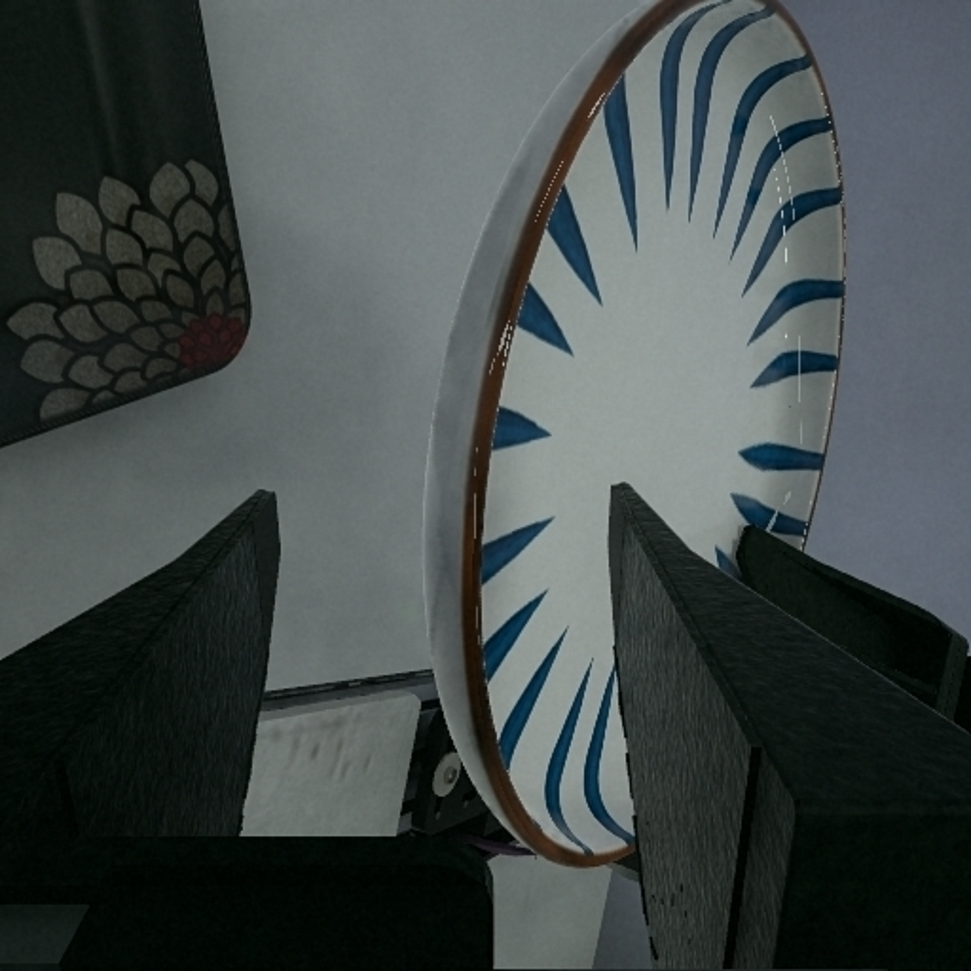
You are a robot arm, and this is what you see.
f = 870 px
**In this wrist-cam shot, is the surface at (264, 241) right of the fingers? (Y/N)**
N

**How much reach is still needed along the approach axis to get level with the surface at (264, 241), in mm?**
222 millimetres

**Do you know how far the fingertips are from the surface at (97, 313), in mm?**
187 millimetres

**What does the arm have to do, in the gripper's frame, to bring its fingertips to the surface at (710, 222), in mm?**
61 millimetres right, 51 millimetres up, 87 millimetres forward

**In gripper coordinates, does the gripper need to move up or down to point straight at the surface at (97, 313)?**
up

